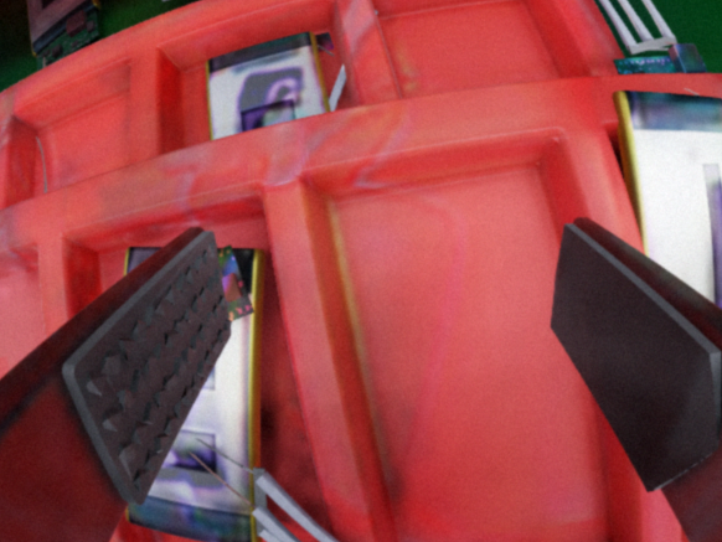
Roughly how far is the surface at (356,231) from the battery pack at (53,24) in the actual scene?
A. 0.256 m
B. 0.140 m
A. 0.256 m
Can you see whether the surface at (356,231) or the surface at (9,159) is farther from the camera?
A. the surface at (356,231)
B. the surface at (9,159)
B. the surface at (9,159)
Is the surface at (651,61) farther from the camera than the battery pack at (53,24), or is it the other way around?
A. the battery pack at (53,24)
B. the surface at (651,61)
A. the battery pack at (53,24)
What depth does the camera see the surface at (550,171) at?
A. 0.074 m
B. 0.148 m
B. 0.148 m
What's the camera's distance to the surface at (352,466)?
A. 0.591 m
B. 0.130 m
C. 1.259 m
D. 0.277 m
B. 0.130 m
What distance separates the surface at (572,108) from the camera?
A. 0.136 m
B. 0.085 m
C. 0.217 m
D. 0.347 m
A. 0.136 m
What depth would a depth sensor at the camera report for the surface at (615,439)?
A. 0.053 m
B. 0.204 m
C. 0.130 m
D. 0.083 m
C. 0.130 m
